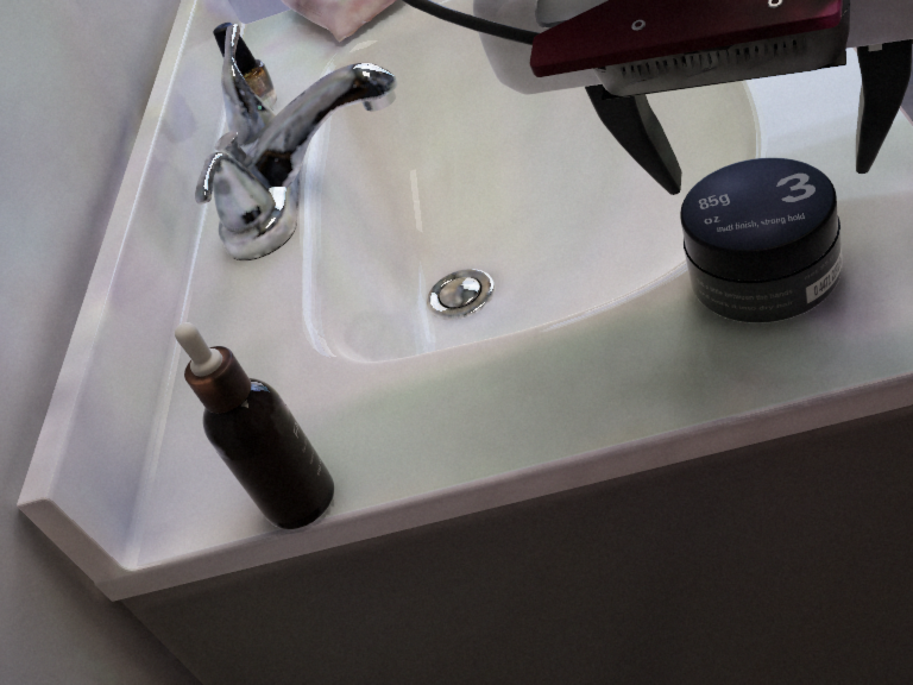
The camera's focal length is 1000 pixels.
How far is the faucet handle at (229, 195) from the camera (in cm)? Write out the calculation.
Real size ≈ 3.4 cm
Opposite edges: (216, 210), (251, 172)
Apparent size = √((251 − 216)² + (210 − 172)²) = 52 px
Distance from the camera = focal length × real size ÷ apparent size = 1000 × 3.4 ÷ 52 = 65.4 cm
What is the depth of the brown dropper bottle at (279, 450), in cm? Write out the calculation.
Real size ≈ 3.7 cm
Opposite edges: (237, 479), (305, 434)
Apparent size = √((305 − 237)² + (479 − 434)²) = 82 px
Distance from the camera = focal length × real size ÷ apparent size = 1000 × 3.7 ÷ 82 = 45.1 cm
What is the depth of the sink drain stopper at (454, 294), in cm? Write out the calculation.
Real size ≈ 3.3 cm
Opposite edges: (441, 301), (479, 283)
Apparent size = √((479 − 441)² + (301 − 283)²) = 42 px
Distance from the camera = focal length × real size ÷ apparent size = 1000 × 3.3 ÷ 42 = 78.6 cm
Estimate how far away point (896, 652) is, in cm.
59.2
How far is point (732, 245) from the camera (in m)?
0.46
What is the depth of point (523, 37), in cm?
36.9
